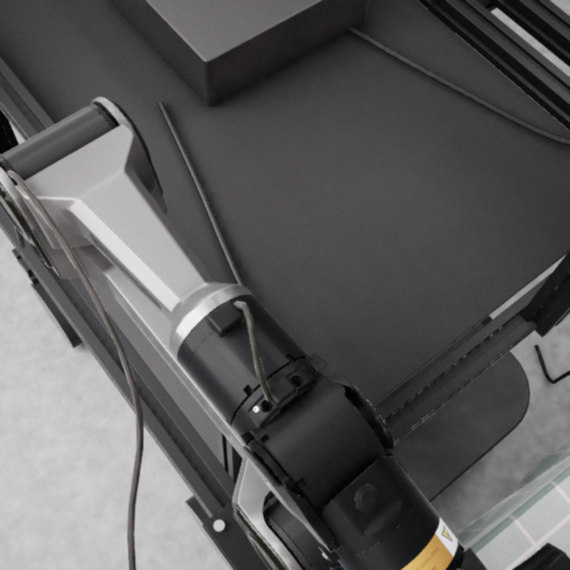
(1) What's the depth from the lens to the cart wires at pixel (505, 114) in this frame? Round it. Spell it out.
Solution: eighty-two centimetres
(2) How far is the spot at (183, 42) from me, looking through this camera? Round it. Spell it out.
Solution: seventy-seven centimetres
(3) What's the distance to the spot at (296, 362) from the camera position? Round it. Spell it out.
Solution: thirty-nine centimetres
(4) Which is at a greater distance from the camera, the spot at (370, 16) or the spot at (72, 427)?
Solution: the spot at (72, 427)
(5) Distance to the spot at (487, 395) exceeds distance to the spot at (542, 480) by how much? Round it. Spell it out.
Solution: fifty-seven centimetres
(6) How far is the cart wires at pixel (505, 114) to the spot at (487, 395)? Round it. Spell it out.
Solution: fifty-three centimetres
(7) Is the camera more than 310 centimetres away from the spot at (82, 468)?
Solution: no
